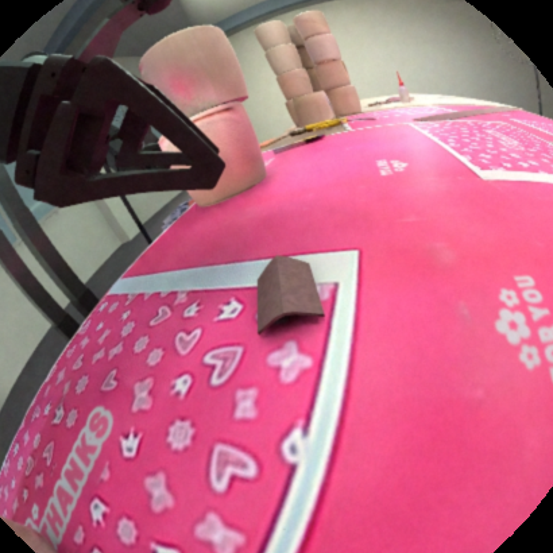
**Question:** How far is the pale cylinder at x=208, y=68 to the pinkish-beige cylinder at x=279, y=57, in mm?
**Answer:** It's about 812 mm.

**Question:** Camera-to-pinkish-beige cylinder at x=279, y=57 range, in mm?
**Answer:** Estimated at 708 mm.

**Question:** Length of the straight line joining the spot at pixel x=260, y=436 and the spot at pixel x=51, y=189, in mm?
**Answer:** 132 mm or so.

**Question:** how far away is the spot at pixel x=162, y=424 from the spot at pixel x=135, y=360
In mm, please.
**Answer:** Around 59 mm.

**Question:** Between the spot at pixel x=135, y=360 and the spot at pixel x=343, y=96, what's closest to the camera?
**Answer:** It looks like the spot at pixel x=135, y=360 is nearer.

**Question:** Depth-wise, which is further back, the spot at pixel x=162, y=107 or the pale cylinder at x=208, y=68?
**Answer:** The pale cylinder at x=208, y=68 is the more distant one.

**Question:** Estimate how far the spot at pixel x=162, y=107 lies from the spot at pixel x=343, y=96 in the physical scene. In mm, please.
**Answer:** Estimated: 1053 mm.

